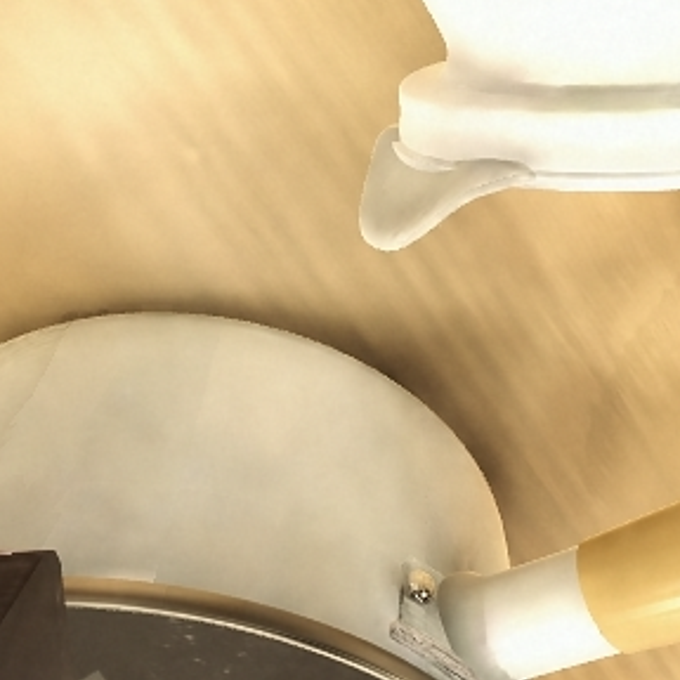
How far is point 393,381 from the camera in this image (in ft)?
0.776

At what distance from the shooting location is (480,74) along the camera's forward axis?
0.143 meters

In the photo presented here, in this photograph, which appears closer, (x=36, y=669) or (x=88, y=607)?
(x=36, y=669)

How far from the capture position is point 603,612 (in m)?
0.173

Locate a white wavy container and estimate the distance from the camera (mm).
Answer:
(558, 17), 127 mm

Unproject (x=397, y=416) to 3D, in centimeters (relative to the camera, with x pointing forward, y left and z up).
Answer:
(22.6, -1.3, -1.7)

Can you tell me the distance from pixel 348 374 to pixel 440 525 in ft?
0.126

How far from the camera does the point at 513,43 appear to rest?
0.135 m

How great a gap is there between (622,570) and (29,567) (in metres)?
0.107

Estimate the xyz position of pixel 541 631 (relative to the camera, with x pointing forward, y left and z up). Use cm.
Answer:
(18.0, -3.5, -5.0)

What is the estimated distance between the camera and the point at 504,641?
18.4 cm

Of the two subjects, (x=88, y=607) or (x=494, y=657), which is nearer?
(x=88, y=607)

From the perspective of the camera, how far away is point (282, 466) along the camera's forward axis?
0.196 m

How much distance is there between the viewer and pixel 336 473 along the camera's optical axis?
0.659 feet

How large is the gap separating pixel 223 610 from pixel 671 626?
0.073 meters

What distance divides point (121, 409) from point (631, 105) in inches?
4.55

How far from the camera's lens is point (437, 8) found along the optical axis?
0.481ft

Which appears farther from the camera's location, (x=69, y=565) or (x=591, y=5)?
(x=69, y=565)
